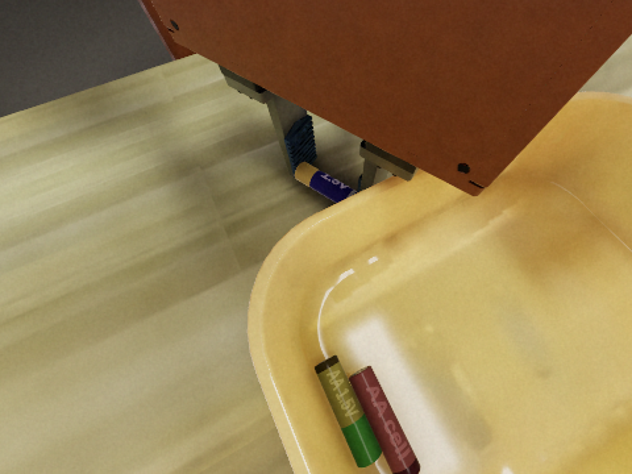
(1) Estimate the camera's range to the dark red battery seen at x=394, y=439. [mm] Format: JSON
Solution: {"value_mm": 125}
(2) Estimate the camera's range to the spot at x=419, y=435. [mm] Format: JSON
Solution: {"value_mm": 135}
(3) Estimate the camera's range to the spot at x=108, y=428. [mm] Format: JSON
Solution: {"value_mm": 155}
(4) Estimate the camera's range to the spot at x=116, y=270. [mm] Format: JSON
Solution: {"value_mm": 190}
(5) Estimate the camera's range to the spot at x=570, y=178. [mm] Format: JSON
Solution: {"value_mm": 175}
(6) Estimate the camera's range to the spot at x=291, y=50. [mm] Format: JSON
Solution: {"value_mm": 91}
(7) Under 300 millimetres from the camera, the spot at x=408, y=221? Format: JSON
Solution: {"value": true}
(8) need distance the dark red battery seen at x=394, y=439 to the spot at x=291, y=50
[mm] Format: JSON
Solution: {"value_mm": 170}
